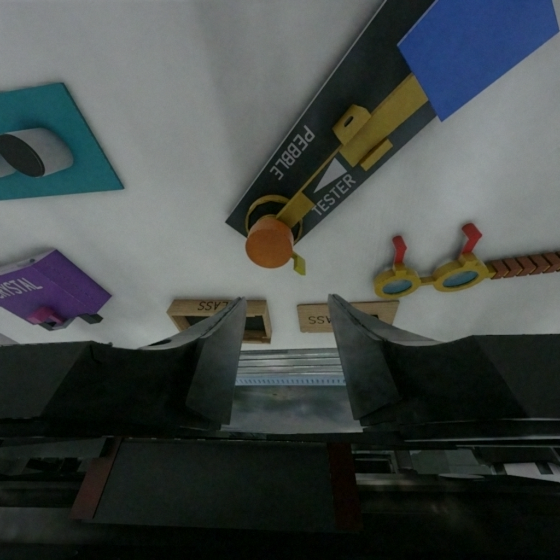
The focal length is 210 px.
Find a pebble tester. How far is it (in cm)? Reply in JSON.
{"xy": [390, 76], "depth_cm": 13.0}
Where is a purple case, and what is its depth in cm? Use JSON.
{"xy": [53, 281], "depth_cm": 25.7}
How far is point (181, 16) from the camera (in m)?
0.130
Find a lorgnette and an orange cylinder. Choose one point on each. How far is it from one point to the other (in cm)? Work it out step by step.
Lorgnette: pixel (543, 260), depth ≈ 20.8 cm
Orange cylinder: pixel (264, 240), depth ≈ 15.4 cm
Difference across the image ≈ 27.1 cm
Depth difference = 20.8 − 15.4 = 5.4 cm
Total distance = √(difference across the image² + depth difference²) = √(27.1² + 5.4²) = 27.6 cm
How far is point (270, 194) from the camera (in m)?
0.184
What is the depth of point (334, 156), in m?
0.132
